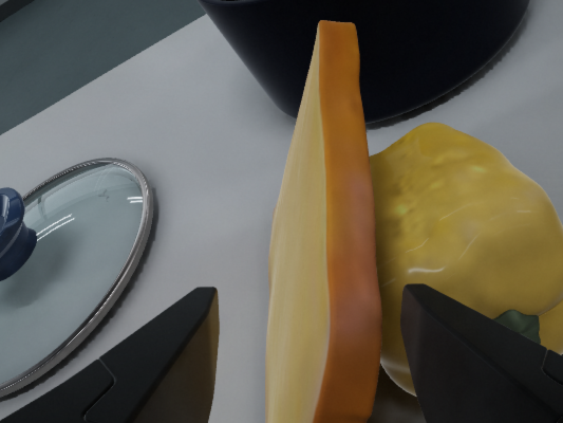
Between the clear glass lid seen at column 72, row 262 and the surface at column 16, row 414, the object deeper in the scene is the clear glass lid seen at column 72, row 262.
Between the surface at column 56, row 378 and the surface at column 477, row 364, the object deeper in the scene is the surface at column 56, row 378.
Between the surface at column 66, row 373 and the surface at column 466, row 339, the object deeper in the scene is the surface at column 66, row 373.
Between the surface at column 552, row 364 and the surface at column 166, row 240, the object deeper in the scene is the surface at column 166, row 240.
